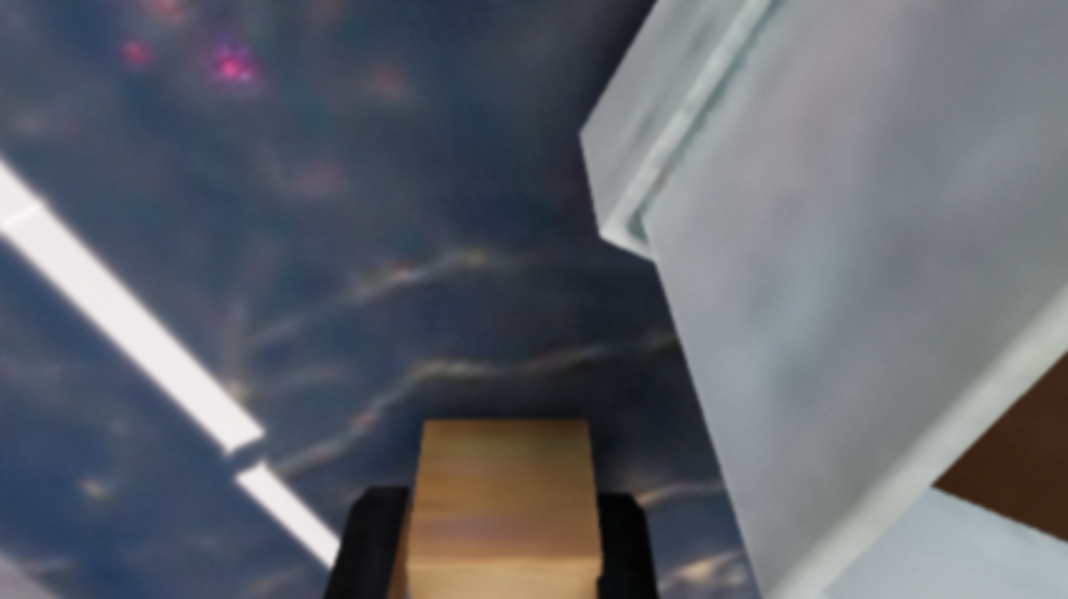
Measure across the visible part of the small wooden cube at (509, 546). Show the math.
True span ≈ 2.9 cm
Opposite edges: (408, 546), (600, 546)
Span in the image = 600 - 408 = 192 px
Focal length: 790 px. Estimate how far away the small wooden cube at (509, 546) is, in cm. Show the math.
Distance = focal length × true span / span in the image = 790 × 2.9 / 192 = 11.9 cm
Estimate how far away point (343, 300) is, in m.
0.130
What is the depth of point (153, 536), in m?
0.158
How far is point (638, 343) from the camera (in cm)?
13.4
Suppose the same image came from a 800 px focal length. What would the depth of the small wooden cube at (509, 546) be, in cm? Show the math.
Distance = focal length × true span / span in the image = 800 × 2.9 / 192 = 12.1 cm
